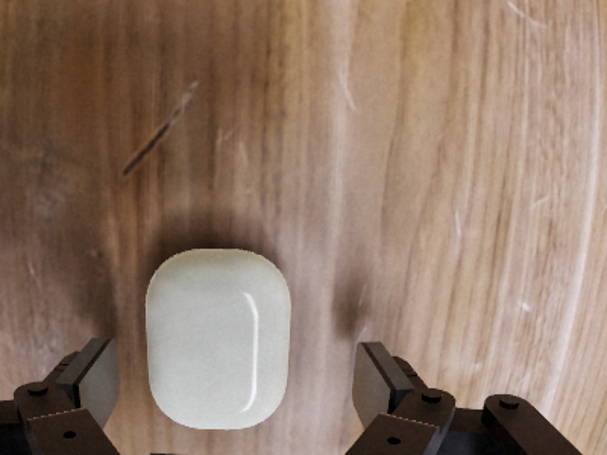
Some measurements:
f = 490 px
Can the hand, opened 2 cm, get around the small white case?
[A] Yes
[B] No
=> B
